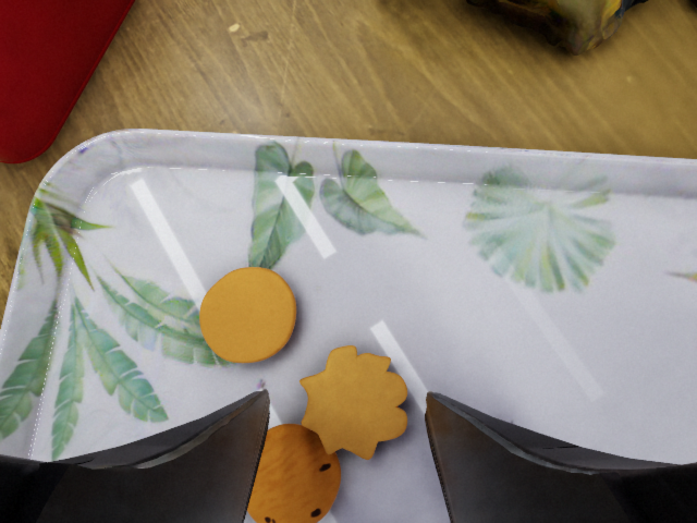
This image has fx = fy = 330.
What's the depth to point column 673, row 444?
146 mm
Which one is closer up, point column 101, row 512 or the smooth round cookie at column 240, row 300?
point column 101, row 512
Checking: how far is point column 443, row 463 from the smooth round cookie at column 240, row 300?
101 mm
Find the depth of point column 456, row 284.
159 mm
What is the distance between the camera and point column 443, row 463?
103 mm
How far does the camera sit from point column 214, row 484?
74 mm
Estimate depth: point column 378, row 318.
157 mm
